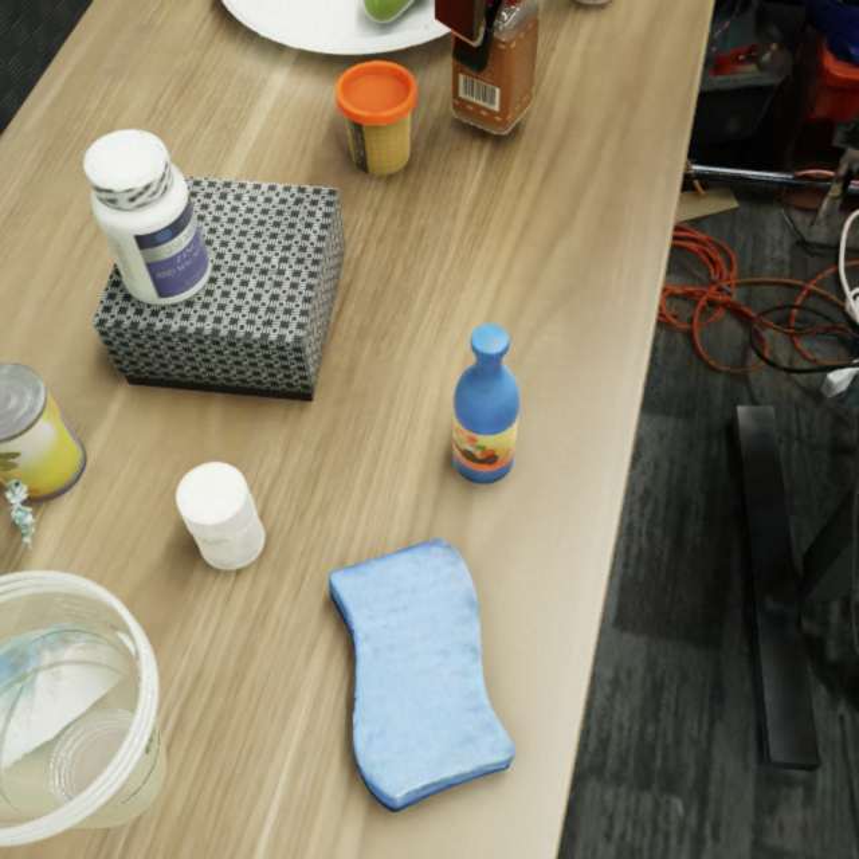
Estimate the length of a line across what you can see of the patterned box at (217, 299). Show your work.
True size: about 11.8 cm
Edge pixels: (210, 383), (229, 179)
Apparent size = sqrt((229 - 210)^2 + (383 - 179)^2) = 205 px
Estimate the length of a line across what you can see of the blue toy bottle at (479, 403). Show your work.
True size: about 3.2 cm
Edge pixels: (453, 403), (519, 403)
Apparent size = 519 - 453 = 66 px
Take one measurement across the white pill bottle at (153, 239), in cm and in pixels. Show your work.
True size: about 4.5 cm
Edge pixels: (111, 253), (199, 225)
Apparent size = sqrt((199 - 111)^2 + (253 - 225)^2) = 92 px
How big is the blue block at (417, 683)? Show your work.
True size: about 11.0 cm
Edge pixels: (385, 554), (444, 788)
Apparent size = sqrt((444 - 385)^2 + (788 - 554)^2) = 241 px
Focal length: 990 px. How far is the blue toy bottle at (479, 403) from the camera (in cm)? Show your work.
Distance from the camera = focal length * true size / apparent size = 990 * 3.2 / 66 = 48.0 cm
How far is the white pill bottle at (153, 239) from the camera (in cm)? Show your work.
Distance from the camera = focal length * true size / apparent size = 990 * 4.5 / 92 = 48.4 cm
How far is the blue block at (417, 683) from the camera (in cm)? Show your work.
Distance from the camera = focal length * true size / apparent size = 990 * 11.0 / 241 = 45.2 cm
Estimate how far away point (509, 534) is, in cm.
51.4
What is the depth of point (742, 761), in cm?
148.4
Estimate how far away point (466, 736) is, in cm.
44.0
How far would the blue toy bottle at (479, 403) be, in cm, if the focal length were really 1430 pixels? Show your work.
Distance from the camera = focal length * true size / apparent size = 1430 * 3.2 / 66 = 69.3 cm
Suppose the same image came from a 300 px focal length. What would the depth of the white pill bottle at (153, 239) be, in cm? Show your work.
Distance from the camera = focal length * true size / apparent size = 300 * 4.5 / 92 = 14.7 cm
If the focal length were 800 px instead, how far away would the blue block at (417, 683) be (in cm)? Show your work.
Distance from the camera = focal length * true size / apparent size = 800 * 11.0 / 241 = 36.5 cm
